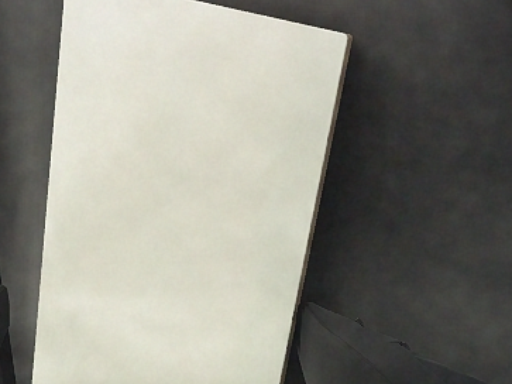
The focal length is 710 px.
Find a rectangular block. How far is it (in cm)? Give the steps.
Location: (157, 369)
Opposite edges: (46, 210), (307, 262)
Apparent span = sqrt((307 - 46)^2 + (262 - 210)^2) = 266 px
True span ≈ 6.1 cm
Depth = focal length * true span / apparent span = 710 * 6.1 / 266 = 16.3 cm
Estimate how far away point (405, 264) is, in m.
0.176
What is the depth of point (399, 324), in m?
0.180
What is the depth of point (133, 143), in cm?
15.6
